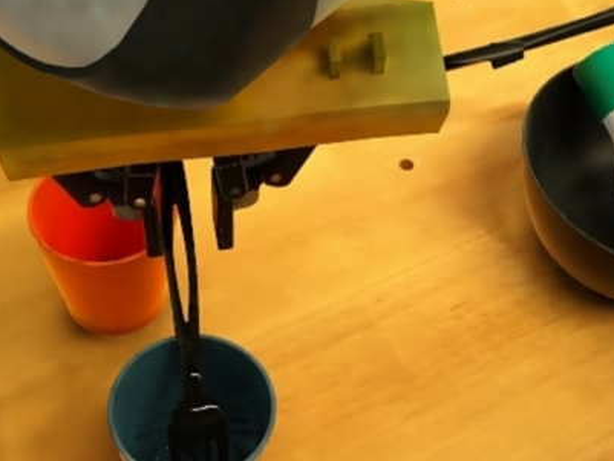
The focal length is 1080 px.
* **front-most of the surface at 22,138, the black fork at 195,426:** The surface at 22,138
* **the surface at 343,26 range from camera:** 324 mm
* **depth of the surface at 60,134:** 304 mm
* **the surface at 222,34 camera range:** 185 mm
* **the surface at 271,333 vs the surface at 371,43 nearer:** The surface at 371,43
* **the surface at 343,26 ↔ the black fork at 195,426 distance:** 249 mm
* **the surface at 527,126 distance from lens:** 644 mm
